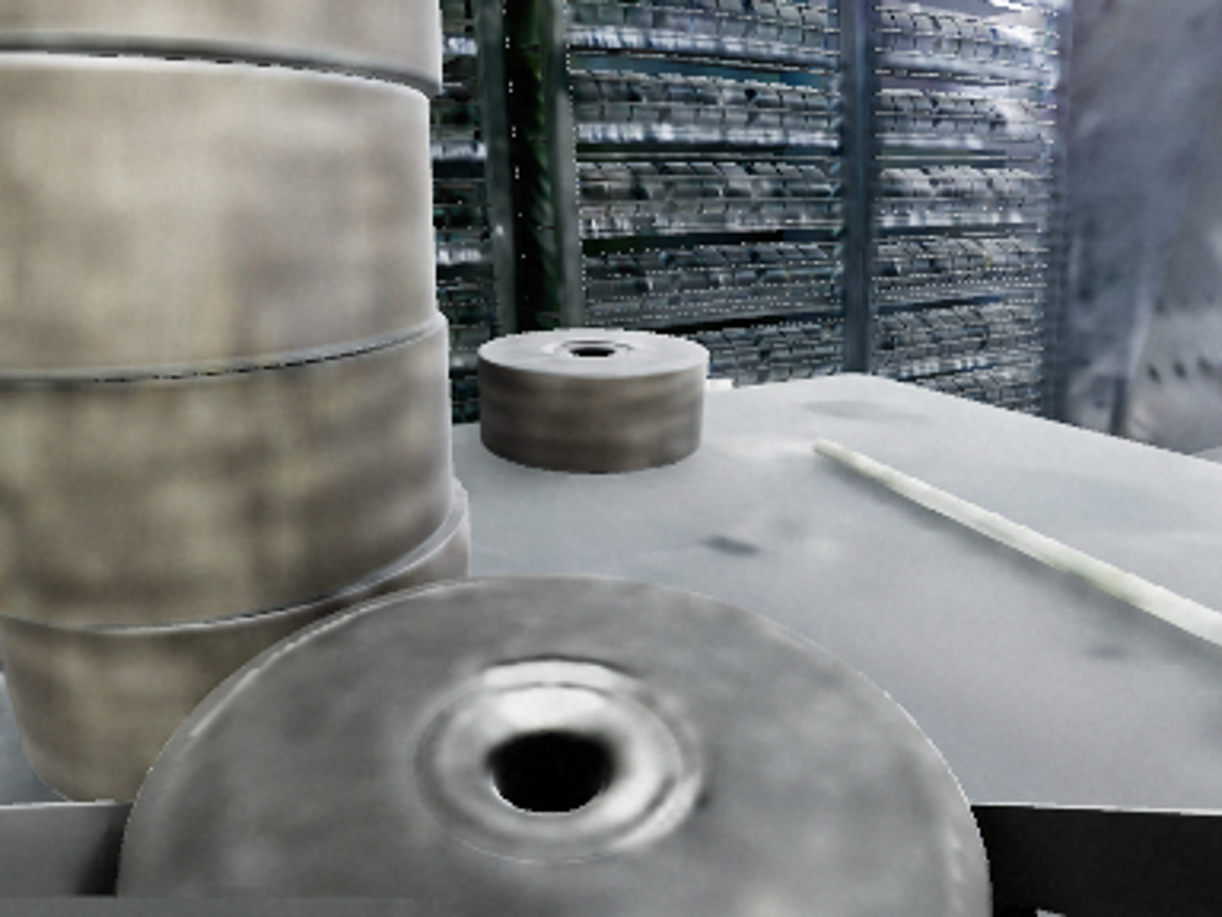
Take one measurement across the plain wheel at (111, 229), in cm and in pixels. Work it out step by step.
True size: about 4.1 cm
Endpoints: (111, 54), (111, 378)
Size in pixels = 378 - 54 = 324 px
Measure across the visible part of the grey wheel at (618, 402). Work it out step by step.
True size: about 9.2 cm
Endpoints: (480, 402), (706, 402)
Size in pixels = 706 - 480 = 226 px
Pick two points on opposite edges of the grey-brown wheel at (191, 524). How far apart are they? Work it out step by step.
True size: about 4.0 cm
Endpoints: (175, 375), (203, 623)
Size in pixels = sqrt((203 - 175)^2 + (623 - 375)^2) = 250 px
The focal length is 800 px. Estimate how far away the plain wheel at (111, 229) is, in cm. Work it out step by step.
Depth = focal length * true size / size in pixels = 800 * 4.1 / 324 = 10.1 cm
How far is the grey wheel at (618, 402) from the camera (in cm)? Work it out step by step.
Depth = focal length * true size / size in pixels = 800 * 9.2 / 226 = 32.6 cm
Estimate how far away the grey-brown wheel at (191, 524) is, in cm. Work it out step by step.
Depth = focal length * true size / size in pixels = 800 * 4.0 / 250 = 12.8 cm
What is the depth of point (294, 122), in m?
0.111
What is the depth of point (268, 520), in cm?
12.6
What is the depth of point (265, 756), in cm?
9.8
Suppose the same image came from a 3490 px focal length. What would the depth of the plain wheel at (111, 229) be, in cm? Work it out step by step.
Depth = focal length * true size / size in pixels = 3490 * 4.1 / 324 = 44.2 cm
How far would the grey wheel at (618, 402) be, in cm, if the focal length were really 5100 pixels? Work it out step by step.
Depth = focal length * true size / size in pixels = 5100 * 9.2 / 226 = 207.6 cm
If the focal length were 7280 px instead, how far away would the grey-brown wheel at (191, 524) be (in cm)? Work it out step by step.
Depth = focal length * true size / size in pixels = 7280 * 4.0 / 250 = 116.5 cm
